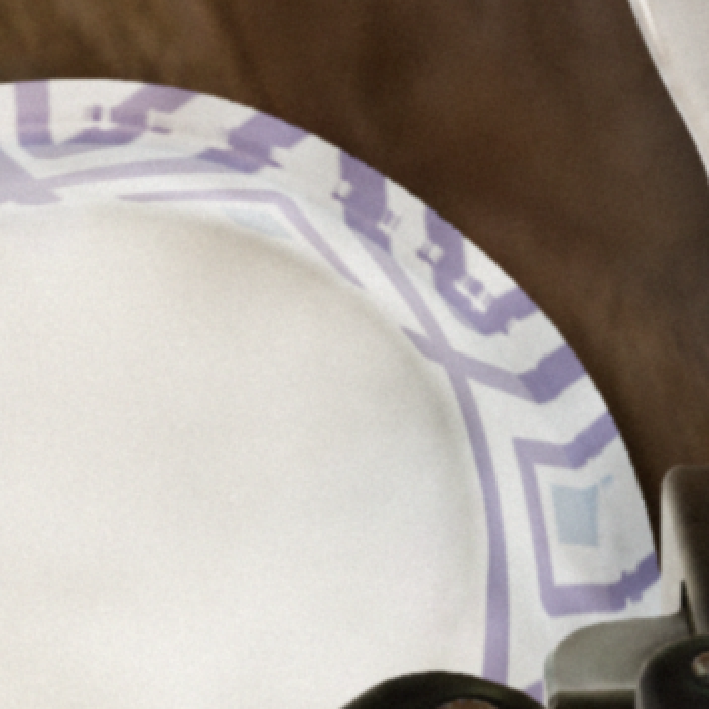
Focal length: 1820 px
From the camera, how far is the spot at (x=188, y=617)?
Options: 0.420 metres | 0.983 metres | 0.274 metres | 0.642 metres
0.274 metres
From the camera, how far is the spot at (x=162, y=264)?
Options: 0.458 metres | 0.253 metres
0.253 metres
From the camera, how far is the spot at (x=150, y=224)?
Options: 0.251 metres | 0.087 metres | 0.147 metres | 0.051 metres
0.251 metres
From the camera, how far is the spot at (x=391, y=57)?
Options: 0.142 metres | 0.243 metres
0.243 metres
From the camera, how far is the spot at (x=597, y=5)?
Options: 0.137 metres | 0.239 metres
0.239 metres
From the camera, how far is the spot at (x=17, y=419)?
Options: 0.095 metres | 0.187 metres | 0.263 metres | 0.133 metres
0.263 metres
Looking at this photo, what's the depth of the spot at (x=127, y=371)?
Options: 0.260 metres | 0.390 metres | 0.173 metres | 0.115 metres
0.260 metres
